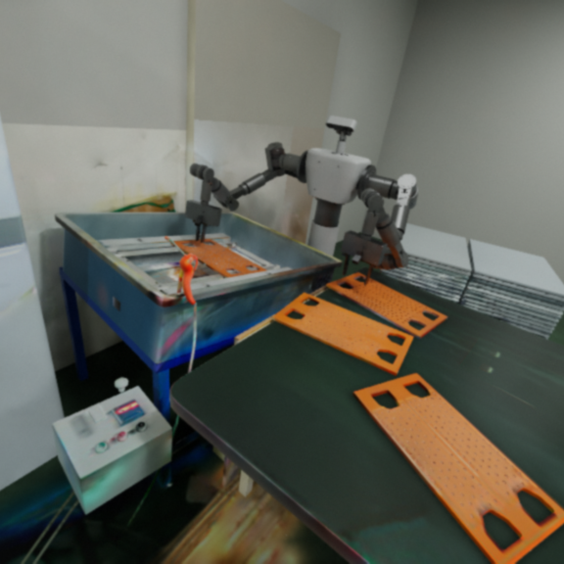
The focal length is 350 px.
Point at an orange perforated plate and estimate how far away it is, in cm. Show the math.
Pixel: (391, 302)
Endpoints: (338, 280), (433, 327)
Size in the image = √((433 - 338)² + (327 - 280)²) = 106 px
Actual size ≈ 44.2 cm
Distance from the camera = focal length × actual size / size in the image = 350 × 44.2 / 106 = 145.9 cm
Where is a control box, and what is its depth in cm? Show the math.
Pixel: (120, 435)
Endpoints: (88, 407), (136, 482)
Size in the image = √((136 - 88)² + (482 - 407)²) = 89 px
Actual size ≈ 25.3 cm
Distance from the camera = focal length × actual size / size in the image = 350 × 25.3 / 89 = 99.5 cm
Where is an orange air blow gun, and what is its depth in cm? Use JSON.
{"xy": [189, 270], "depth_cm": 103.0}
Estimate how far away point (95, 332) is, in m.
1.989
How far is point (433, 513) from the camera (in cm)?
69.5
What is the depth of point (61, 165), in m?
1.530
